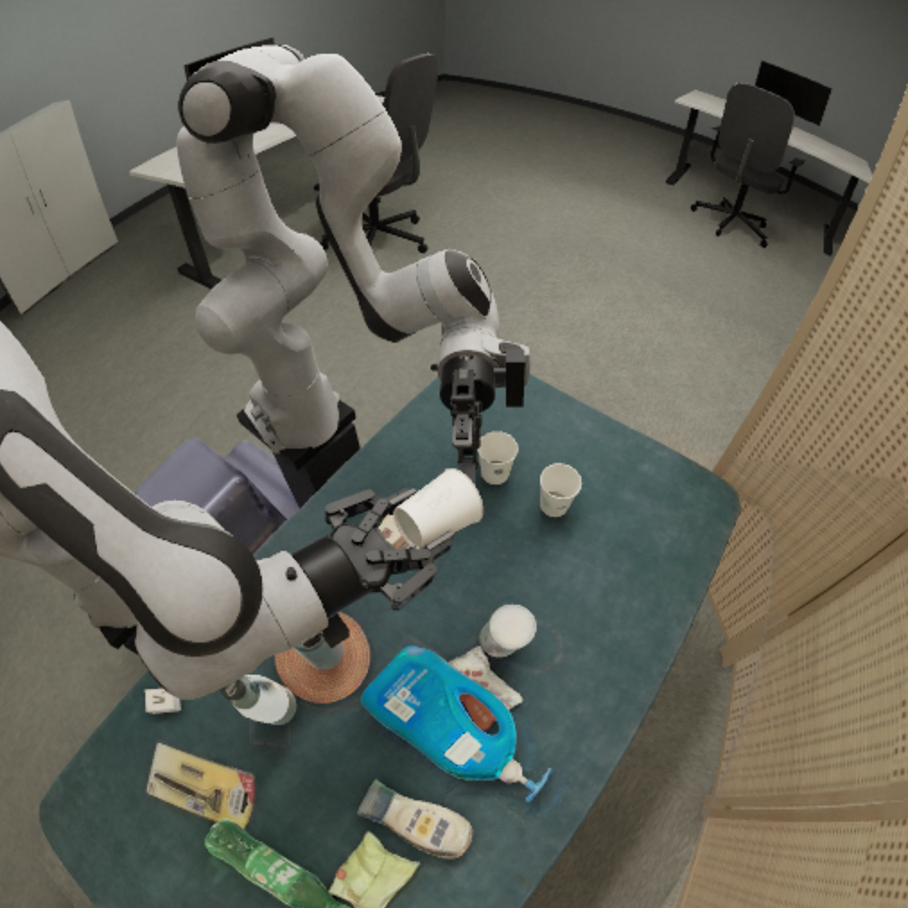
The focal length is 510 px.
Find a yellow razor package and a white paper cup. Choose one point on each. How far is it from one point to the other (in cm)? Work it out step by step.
Yellow razor package: pixel (167, 776), depth ≈ 57.6 cm
White paper cup: pixel (445, 514), depth ≈ 54.9 cm
Offset in the image plane ≈ 64.1 cm
Depth offset = 57.6 - 54.9 = 2.7 cm
Distance = √(offset in the image plane² + depth offset²) = √(64.1² + 2.7²) = 64.2 cm
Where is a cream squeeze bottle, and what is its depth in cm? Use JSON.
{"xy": [417, 826], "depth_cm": 56.1}
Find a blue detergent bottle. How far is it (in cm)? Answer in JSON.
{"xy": [427, 691], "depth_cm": 65.8}
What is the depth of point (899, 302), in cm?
69.4
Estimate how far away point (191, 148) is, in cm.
50.3
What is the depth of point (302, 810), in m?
0.590
